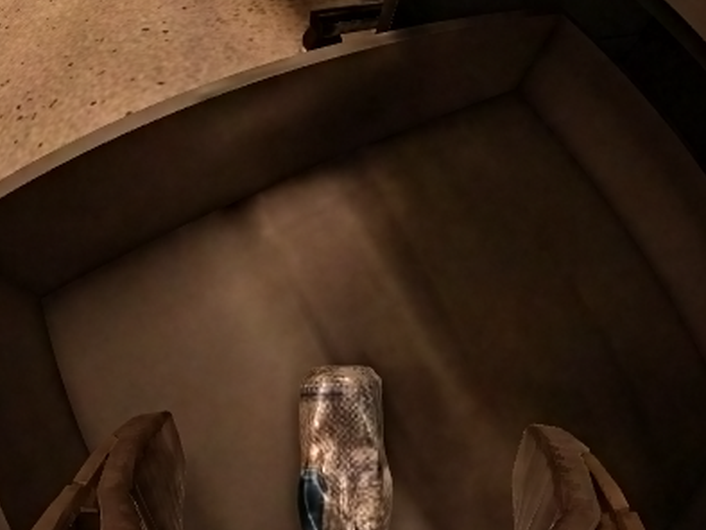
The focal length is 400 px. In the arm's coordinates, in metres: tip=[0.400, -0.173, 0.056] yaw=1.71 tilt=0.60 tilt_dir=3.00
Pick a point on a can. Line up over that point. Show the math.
Can: pixel (343, 529)
Spot straight below the gripper: (321, 437)
Offset right in the image: about 0.013 m
Offset up in the image: about -0.057 m
Image right, in the arm's axes = (cos(yaw), sin(yaw)) = (cos(1.71), sin(1.71)) = (-0.139, 0.990)
Image up, in the arm's axes = (-sin(yaw), cos(yaw)) = (-0.990, -0.139)
Move = offset right * image right + offset up * image up = 0.013 * (-0.139, 0.990) + (-0.057) * (-0.990, -0.139) = (0.055, 0.021) m
Goal = tip + move = (0.400, -0.173) + (0.055, 0.021) = (0.455, -0.152) m
Distance to move = sqrt(0.055^2 + 0.021^2) = 0.059 m
Lined up before moving (within 0.02 m)? 0.059 >= 0.02, so no
